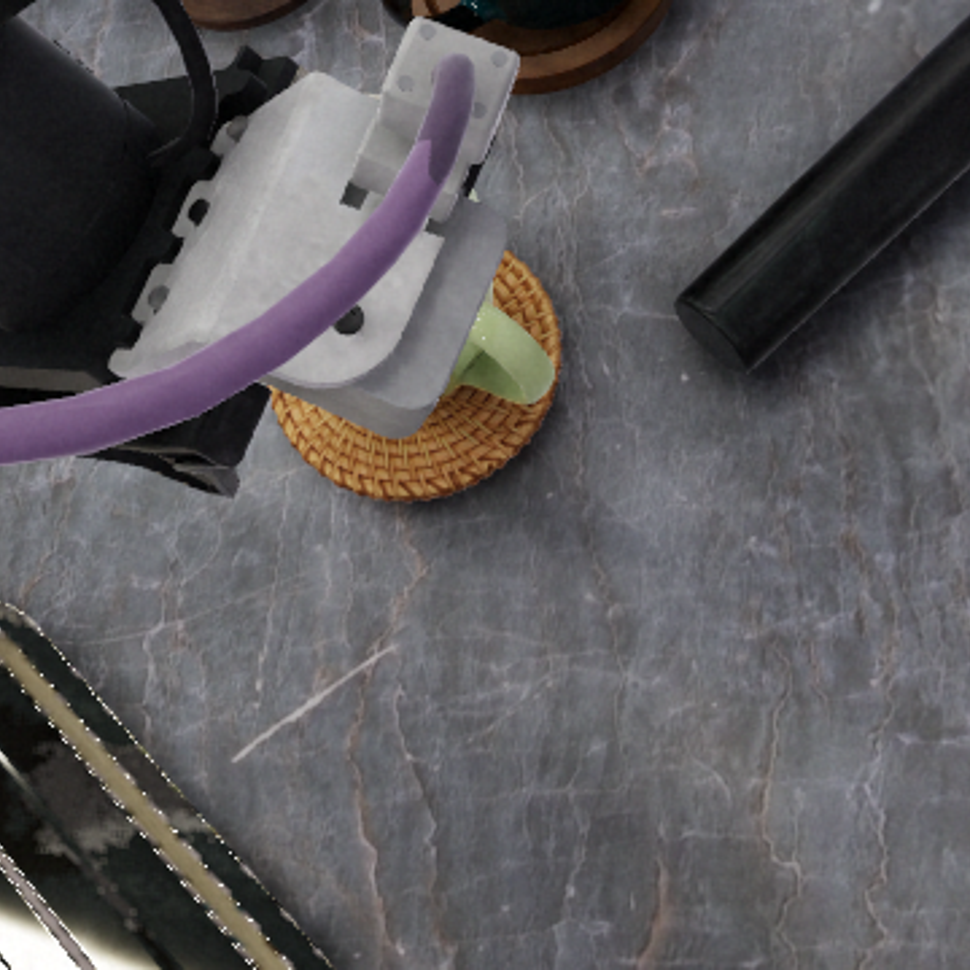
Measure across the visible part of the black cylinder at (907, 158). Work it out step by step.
Real size ≈ 3.7 cm
Endpoints: (865, 113), (940, 193)
Size in pixels = √((940 - 865)² + (193 - 113)²) = 110 px
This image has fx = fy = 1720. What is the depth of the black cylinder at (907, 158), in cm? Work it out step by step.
Depth = focal length × real size / size in pixels = 1720 × 3.7 / 110 = 57.9 cm
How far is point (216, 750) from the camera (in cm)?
60.3
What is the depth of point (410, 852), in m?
0.573
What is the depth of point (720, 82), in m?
0.639
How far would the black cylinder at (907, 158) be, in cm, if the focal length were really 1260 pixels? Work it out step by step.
Depth = focal length × real size / size in pixels = 1260 × 3.7 / 110 = 42.4 cm
